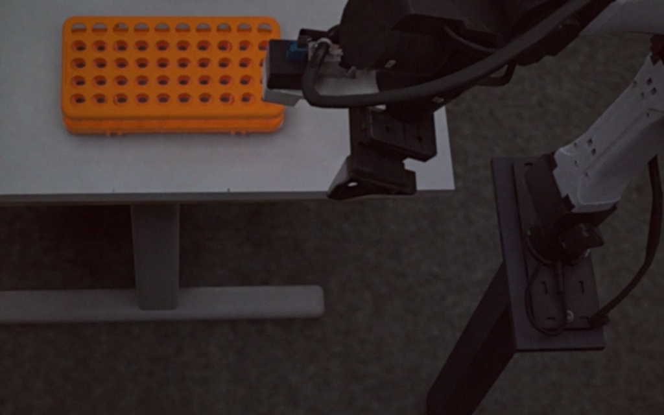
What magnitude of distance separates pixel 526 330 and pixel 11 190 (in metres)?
0.559

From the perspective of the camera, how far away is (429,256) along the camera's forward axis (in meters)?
2.036

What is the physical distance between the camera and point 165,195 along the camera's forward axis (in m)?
1.391

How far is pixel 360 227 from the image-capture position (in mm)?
2045

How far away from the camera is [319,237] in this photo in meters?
2.029

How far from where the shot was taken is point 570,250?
1.278 meters

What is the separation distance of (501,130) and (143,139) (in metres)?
0.888

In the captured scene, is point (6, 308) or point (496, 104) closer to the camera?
point (6, 308)

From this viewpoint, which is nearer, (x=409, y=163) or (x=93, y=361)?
(x=409, y=163)

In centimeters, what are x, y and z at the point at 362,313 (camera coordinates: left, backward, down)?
(-4.7, -198.2, 16.2)

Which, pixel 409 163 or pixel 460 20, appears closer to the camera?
pixel 460 20

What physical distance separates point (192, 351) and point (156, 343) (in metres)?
0.055

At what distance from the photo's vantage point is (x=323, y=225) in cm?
203.9

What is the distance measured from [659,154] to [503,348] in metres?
0.709

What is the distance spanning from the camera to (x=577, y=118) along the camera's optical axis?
7.142 ft

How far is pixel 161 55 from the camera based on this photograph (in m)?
1.405

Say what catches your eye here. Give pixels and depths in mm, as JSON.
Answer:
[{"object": "orange plastic test tube rack", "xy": [134, 117], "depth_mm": 1373}]

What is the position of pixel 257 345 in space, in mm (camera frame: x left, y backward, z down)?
(111, -1942, 207)
